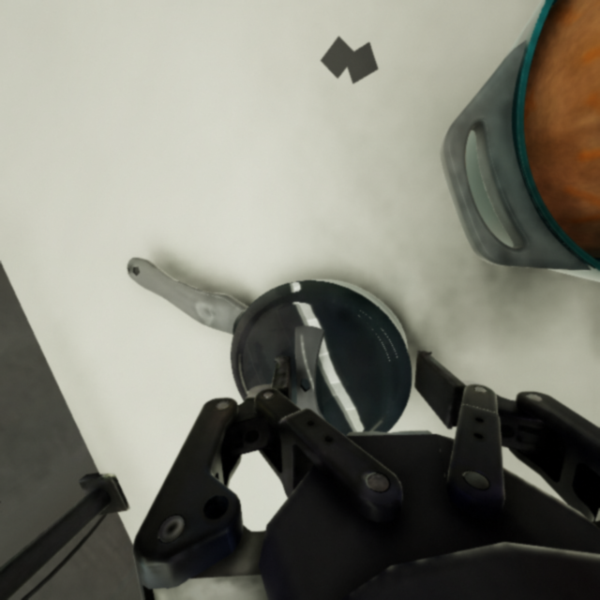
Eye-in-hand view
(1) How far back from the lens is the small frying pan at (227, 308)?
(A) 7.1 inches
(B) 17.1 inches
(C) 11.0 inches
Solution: (A) 7.1 inches
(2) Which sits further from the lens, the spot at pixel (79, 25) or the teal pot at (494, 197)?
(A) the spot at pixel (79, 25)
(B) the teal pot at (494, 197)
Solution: (A) the spot at pixel (79, 25)
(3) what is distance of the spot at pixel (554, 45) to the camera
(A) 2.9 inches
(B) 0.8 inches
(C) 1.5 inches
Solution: (A) 2.9 inches
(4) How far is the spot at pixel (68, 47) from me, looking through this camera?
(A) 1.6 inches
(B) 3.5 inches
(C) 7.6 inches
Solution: (C) 7.6 inches
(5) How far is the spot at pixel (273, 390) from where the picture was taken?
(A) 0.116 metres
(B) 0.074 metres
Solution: (A) 0.116 metres
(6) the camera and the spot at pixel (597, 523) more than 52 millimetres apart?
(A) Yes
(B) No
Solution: (A) Yes
